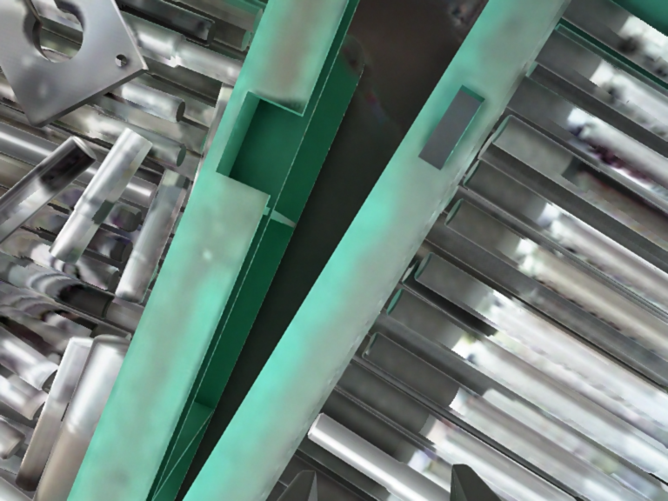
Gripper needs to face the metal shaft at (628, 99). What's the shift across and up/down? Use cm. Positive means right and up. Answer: (7.6, 6.8)
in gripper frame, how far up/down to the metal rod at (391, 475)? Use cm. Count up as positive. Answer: -5.5
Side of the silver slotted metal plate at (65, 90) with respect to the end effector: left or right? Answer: left
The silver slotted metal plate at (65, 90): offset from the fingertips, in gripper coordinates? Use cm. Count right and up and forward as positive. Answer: (-11.3, 6.9, 11.2)
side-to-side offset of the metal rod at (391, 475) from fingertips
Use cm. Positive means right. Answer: 0.6
